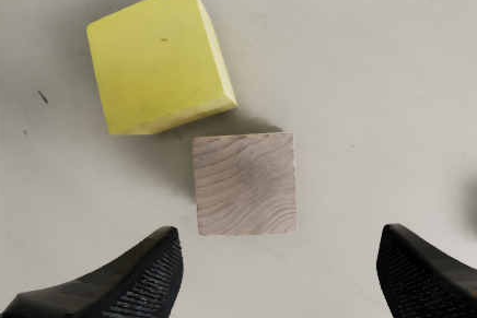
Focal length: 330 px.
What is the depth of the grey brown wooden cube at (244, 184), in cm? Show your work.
Real size ≈ 4.9 cm
Endpoints: (194, 186), (296, 182)
Size in the image = √((296 - 194)² + (186 - 182)²) = 102 px
Depth = focal length × real size / size in the image = 330 × 4.9 / 102 = 15.9 cm
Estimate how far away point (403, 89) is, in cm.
20.3
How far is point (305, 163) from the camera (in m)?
0.21
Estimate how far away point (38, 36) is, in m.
0.21
